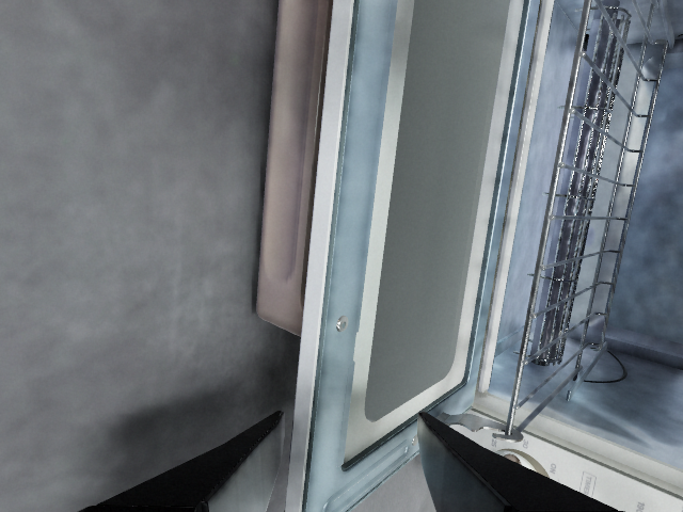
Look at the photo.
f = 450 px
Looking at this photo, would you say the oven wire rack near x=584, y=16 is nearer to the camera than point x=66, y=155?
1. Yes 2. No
2
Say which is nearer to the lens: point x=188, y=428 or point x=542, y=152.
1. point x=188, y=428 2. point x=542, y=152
1
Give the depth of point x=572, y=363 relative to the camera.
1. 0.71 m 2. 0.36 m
2
